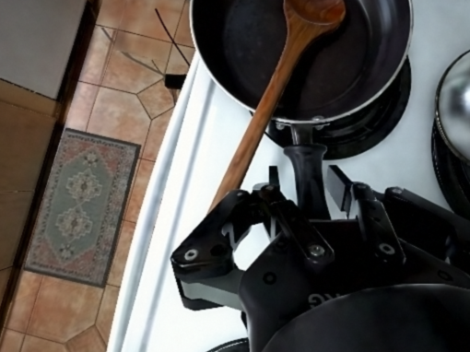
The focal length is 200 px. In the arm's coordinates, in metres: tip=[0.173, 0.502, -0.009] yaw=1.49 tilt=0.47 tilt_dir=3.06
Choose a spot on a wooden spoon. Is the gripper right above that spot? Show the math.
Wooden spoon: pixel (306, 25)
Going straight down, the gripper lands at: (293, 176)
Offset right in the image ≈ 0.011 m
Offset up in the image ≈ 0.144 m
Image right, in the arm's axes = (cos(yaw), sin(yaw)) = (cos(1.49), sin(1.49)) = (0.081, 0.997)
Image up, in the arm's axes = (-sin(yaw), cos(yaw)) = (-0.997, 0.081)
Move = offset right × image right + offset up × image up = 0.011 × (0.081, 0.997) + 0.144 × (-0.997, 0.081) = (-0.143, 0.023) m
New position = tip + move = (0.173, 0.502) + (-0.143, 0.023) = (0.030, 0.525) m
Length of the move = √((-0.143)² + 0.023²) = 0.145 m
Lined up (within 0.02 m)? 0.145 ≥ 0.02, so no
